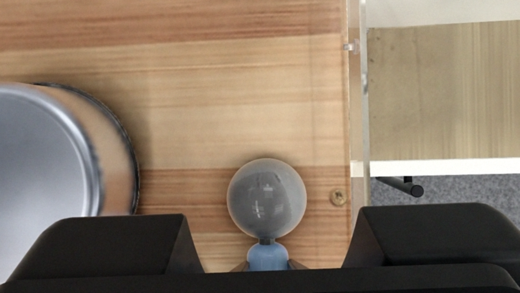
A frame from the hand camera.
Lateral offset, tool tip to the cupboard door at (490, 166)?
17.8 cm to the right
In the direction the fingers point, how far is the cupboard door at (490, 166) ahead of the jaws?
11.3 cm
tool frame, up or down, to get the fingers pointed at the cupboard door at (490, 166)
down
